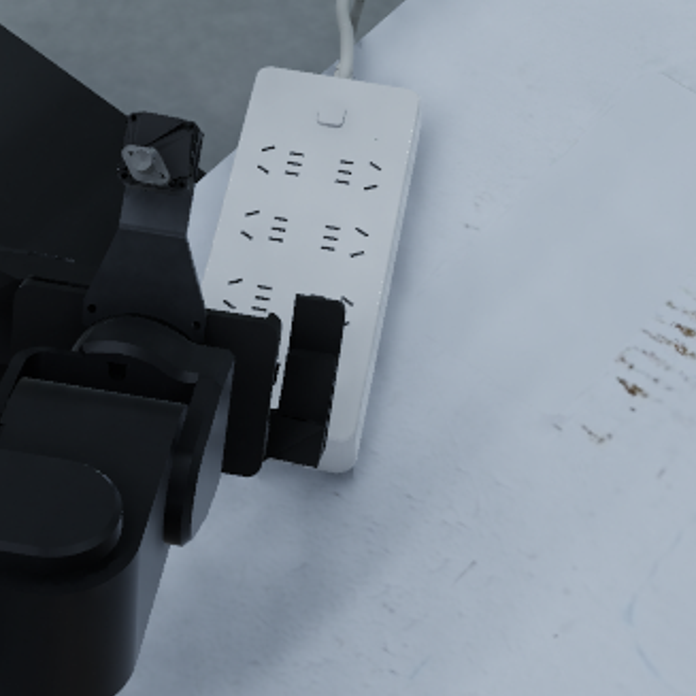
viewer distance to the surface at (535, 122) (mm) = 925
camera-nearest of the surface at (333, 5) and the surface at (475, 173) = surface at (475, 173)
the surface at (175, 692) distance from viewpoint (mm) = 729
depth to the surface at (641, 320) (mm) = 857
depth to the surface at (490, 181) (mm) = 900
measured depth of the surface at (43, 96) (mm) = 1533
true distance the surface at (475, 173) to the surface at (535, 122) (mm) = 48
